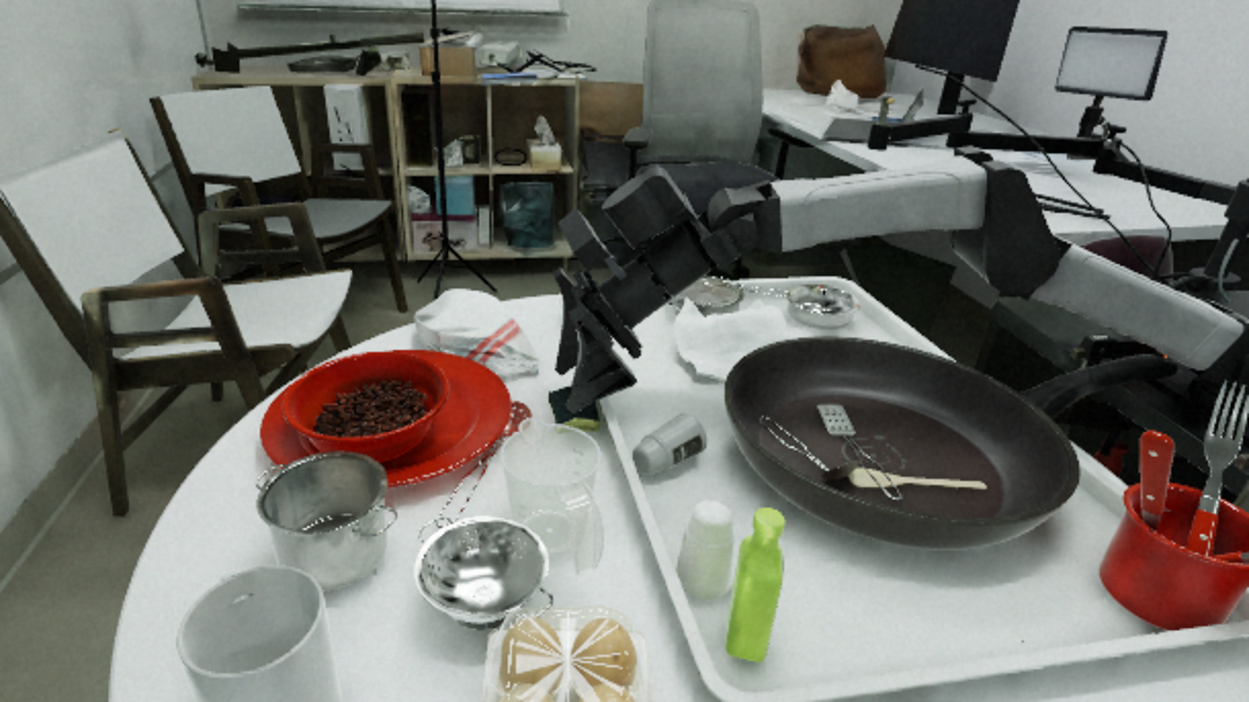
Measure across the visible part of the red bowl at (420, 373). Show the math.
Actual size ~ 15.6 cm
Edge pixels: (283, 407), (442, 407)
Apparent size = 442 - 283 = 159 px
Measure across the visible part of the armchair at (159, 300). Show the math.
Actual size ~ 59.5 cm
Edge pixels: (67, 341), (314, 233)
Apparent size = sqrt((314 - 67)**2 + (341 - 233)**2) = 270 px
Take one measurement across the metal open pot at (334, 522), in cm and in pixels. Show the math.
Actual size ~ 11.2 cm
Edge pixels: (311, 456), (349, 585)
Apparent size = sqrt((349 - 311)**2 + (585 - 456)**2) = 134 px
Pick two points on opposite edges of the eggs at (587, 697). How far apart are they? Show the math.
Actual size ~ 10.8 cm
Edge pixels: (481, 697), (652, 697)
Apparent size = 652 - 481 = 171 px
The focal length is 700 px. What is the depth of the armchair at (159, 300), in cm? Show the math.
Distance from the camera = focal length * actual size / apparent size = 700 * 59.5 / 270 = 154.3 cm
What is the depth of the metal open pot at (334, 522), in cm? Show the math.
Distance from the camera = focal length * actual size / apparent size = 700 * 11.2 / 134 = 58.5 cm
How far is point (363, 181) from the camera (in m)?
2.451
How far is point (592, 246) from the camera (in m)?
0.650
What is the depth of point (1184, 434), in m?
0.695
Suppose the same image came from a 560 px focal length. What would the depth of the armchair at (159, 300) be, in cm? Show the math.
Distance from the camera = focal length * actual size / apparent size = 560 * 59.5 / 270 = 123.4 cm
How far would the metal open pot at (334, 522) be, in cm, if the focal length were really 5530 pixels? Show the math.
Distance from the camera = focal length * actual size / apparent size = 5530 * 11.2 / 134 = 462.2 cm
